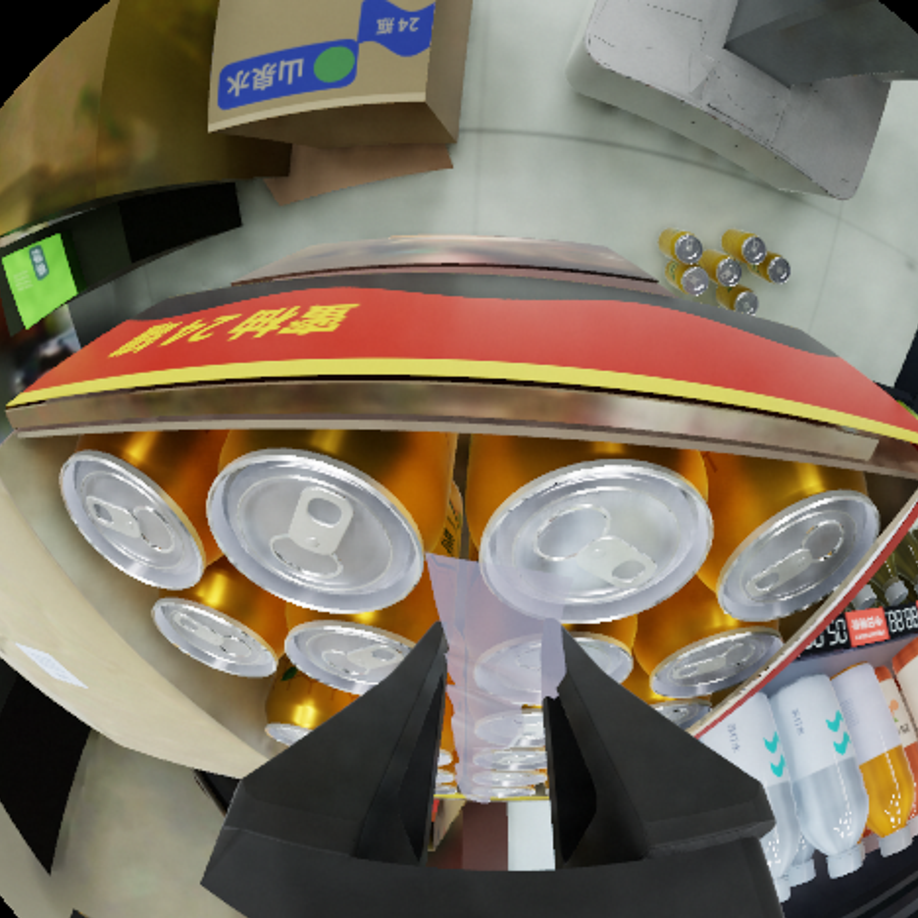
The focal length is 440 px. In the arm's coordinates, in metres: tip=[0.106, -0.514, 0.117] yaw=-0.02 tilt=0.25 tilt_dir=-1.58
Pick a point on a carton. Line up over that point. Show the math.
Carton: at (420, 259)
Going straight down, the gripper lands at: (496, 442)
Gap right in the picture ≈ -0.058 m
Gap up in the picture ≈ 0.053 m
Picture right, in the arm's axes = (cos(yaw), sin(yaw)) = (cos(-0.02), sin(-0.02)) = (1.000, -0.020)
Picture up, in the arm's axes = (-sin(yaw), cos(yaw)) = (0.020, 1.000)
Move = gap right × picture right + gap up × picture up = -0.058 × (1.000, -0.020) + 0.053 × (0.020, 1.000) = (-0.057, 0.054) m
New position = tip + move = (0.106, -0.514) + (-0.057, 0.054) = (0.049, -0.460) m
Length of the move = √((-0.057)² + 0.054²) = 0.079 m
Lined up already (within 0.02 m)? 0.079 ≥ 0.02, so no
